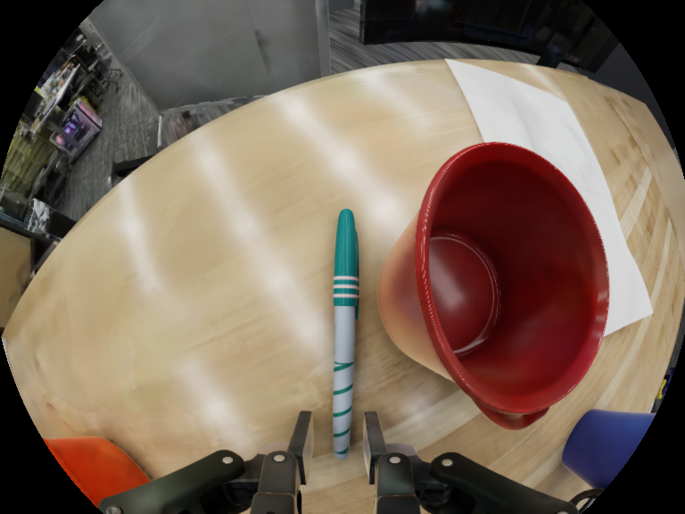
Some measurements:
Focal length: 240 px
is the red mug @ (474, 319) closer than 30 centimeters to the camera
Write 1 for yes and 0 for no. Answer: 1
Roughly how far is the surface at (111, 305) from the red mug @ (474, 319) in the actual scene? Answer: ~26 centimeters.
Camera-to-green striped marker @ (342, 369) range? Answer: ~11 centimeters.
